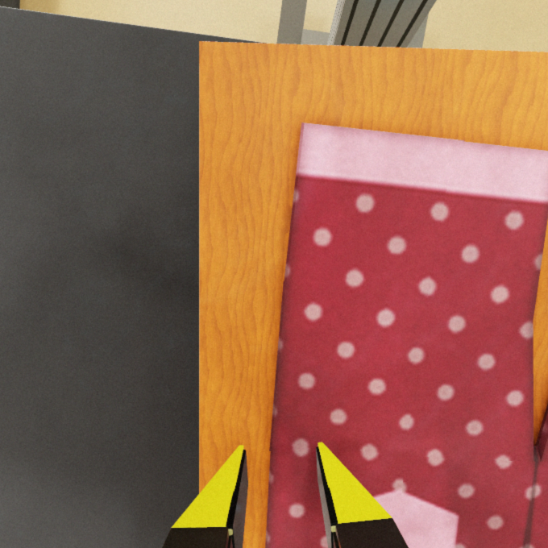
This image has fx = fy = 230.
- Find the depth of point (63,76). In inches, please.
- approx. 7.2 inches
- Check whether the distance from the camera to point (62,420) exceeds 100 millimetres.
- yes
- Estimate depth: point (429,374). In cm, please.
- approx. 11.7 centimetres
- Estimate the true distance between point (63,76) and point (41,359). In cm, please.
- approx. 23.2 centimetres
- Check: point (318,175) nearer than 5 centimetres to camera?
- no
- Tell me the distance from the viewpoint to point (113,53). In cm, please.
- approx. 18.1 centimetres
